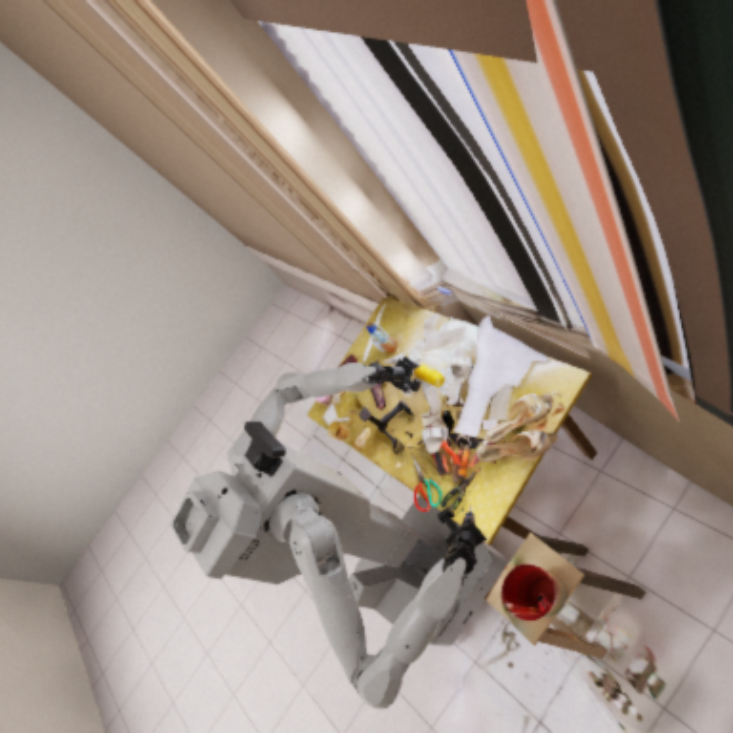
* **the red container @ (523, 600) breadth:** 0.21 meters
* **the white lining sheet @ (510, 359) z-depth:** 2.06 meters
